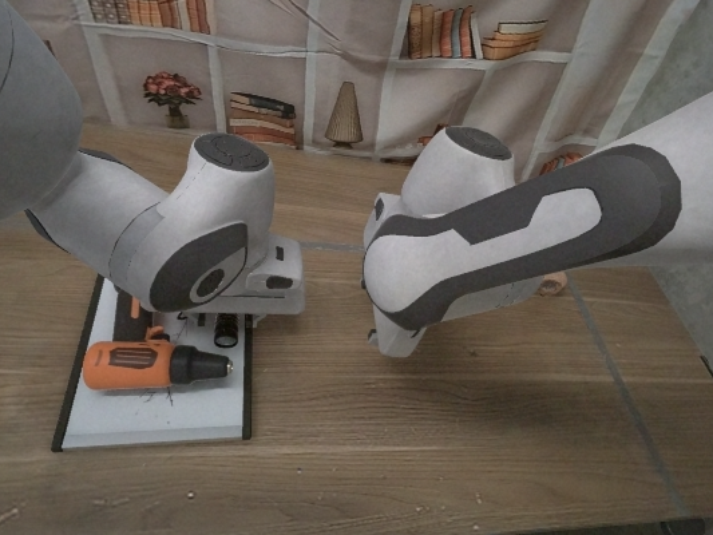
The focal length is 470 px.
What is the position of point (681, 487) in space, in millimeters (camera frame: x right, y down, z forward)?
(487, 329, 682)

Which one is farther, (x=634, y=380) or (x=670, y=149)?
(x=634, y=380)

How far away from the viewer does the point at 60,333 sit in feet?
2.082

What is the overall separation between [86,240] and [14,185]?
8.28 inches

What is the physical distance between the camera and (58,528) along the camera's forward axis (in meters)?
0.500

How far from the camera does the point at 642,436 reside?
0.725 m

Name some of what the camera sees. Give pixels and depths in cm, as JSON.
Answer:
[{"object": "black flashlight", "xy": [222, 327], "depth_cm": 64.6}]

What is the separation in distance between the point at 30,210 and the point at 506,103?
34.30 inches

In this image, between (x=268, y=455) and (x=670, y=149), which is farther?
(x=268, y=455)

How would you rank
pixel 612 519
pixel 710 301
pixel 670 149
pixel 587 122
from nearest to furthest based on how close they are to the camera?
pixel 670 149
pixel 612 519
pixel 710 301
pixel 587 122

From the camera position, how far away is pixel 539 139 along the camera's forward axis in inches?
40.92

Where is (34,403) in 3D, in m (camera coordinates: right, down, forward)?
(-0.377, 0.159, 0.573)

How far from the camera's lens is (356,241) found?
865mm

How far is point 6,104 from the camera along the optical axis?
0.197 metres

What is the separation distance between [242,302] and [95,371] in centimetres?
17.8

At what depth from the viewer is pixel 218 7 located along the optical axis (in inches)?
30.55

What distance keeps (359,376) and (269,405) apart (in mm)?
134

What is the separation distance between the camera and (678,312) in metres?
0.935
